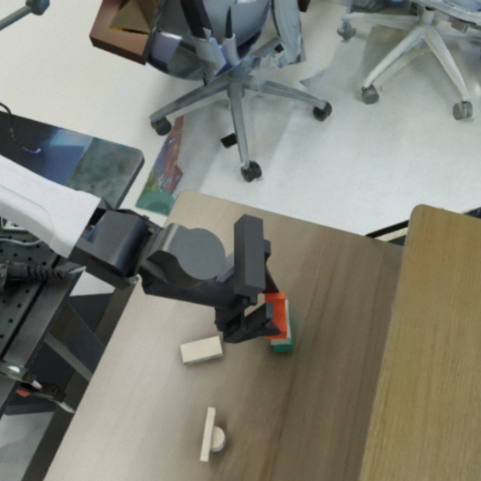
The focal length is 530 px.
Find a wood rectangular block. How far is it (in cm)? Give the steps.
Pixel: (212, 346)
Edge pixels: (182, 355), (221, 345)
Size in the image = √((221 - 182)² + (355 - 345)²) = 40 px
Actual size ≈ 6.0 cm
Distance from the camera = focal length · actual size / size in the image = 530 · 6.0 / 40 = 79.5 cm
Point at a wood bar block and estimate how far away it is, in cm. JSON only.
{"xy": [204, 458], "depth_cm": 70.5}
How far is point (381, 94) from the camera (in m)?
2.055
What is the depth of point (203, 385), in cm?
79.3
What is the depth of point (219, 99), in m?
2.017
